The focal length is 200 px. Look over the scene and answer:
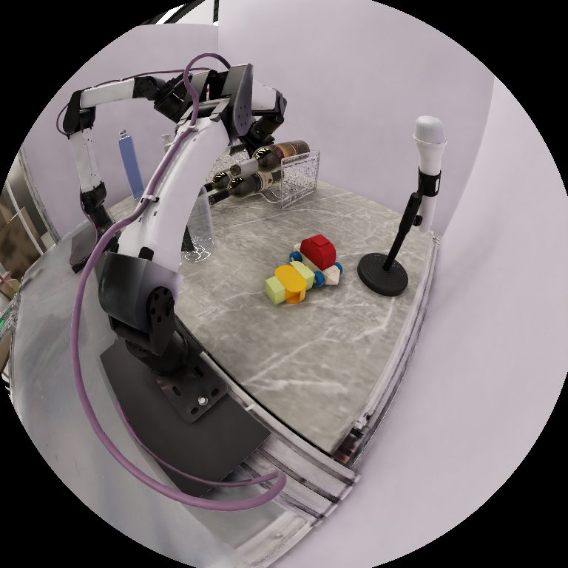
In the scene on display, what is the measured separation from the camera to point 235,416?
19.9cm

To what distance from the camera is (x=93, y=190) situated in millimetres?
373

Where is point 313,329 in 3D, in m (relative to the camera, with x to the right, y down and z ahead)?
(0.046, 0.071, 0.312)

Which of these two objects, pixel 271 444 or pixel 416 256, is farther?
pixel 416 256

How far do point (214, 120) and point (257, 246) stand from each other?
0.287 meters

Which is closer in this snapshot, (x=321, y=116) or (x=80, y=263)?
(x=80, y=263)

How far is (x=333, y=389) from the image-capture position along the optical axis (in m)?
0.249

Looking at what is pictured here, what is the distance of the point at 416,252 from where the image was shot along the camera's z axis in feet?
1.523

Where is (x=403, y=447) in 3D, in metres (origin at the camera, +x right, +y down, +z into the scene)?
(0.136, 0.186, 0.152)

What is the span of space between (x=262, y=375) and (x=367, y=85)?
83.3cm

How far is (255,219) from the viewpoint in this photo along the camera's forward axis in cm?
52.2

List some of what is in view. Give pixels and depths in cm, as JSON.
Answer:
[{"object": "dark wine bottle", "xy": [266, 161], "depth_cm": 44.1}, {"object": "red toy car", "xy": [329, 274], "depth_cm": 35.1}, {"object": "blue square bottle", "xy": [133, 170], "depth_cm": 54.6}, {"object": "black round stand", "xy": [388, 274], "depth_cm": 37.2}, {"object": "white microphone", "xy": [430, 135], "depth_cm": 16.4}]

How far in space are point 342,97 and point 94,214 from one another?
0.916 metres

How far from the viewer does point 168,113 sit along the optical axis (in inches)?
12.40

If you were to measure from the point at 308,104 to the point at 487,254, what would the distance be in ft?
2.540

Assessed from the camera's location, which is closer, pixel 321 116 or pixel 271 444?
pixel 271 444

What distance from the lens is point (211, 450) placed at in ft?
0.546

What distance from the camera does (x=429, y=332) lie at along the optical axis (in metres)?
0.310
